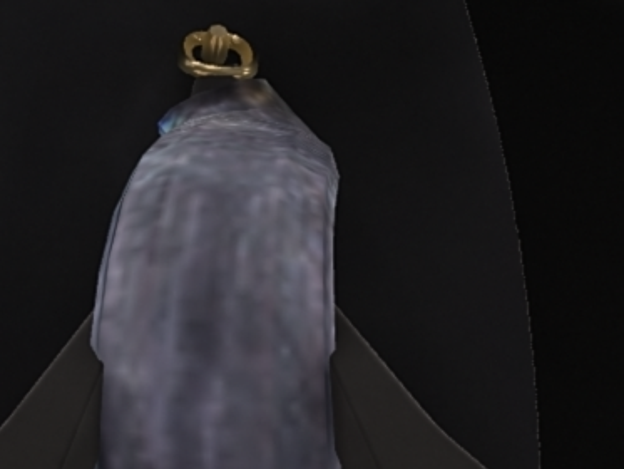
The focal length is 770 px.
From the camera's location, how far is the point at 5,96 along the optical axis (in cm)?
15.6

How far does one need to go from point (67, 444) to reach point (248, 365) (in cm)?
2.2

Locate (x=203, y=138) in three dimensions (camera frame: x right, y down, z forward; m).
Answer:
(-0.016, -0.014, 0.107)

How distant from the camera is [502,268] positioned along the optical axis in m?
0.159

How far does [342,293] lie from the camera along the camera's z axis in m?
0.151

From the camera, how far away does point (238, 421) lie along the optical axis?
8.5 centimetres

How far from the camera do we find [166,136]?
0.365 feet

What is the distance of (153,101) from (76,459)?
0.329 feet

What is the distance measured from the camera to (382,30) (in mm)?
186

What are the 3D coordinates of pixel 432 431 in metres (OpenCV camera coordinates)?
(0.011, 0.018, 0.077)

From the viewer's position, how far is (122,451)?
86 mm

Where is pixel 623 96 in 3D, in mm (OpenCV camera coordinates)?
(89, -41, 235)

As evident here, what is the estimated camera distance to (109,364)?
0.087m

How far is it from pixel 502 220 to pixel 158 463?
9.8 cm

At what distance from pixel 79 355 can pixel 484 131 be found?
0.109m

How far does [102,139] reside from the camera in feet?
0.502
